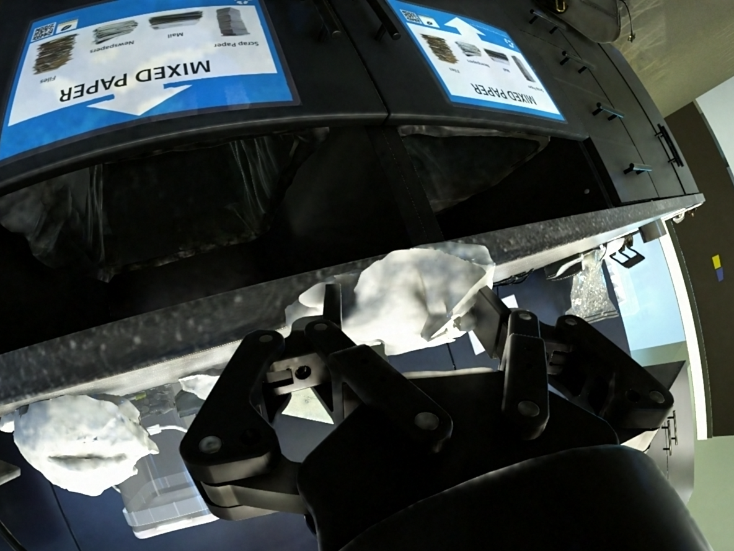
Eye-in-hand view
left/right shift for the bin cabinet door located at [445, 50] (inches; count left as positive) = -5
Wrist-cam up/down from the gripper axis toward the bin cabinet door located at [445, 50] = up
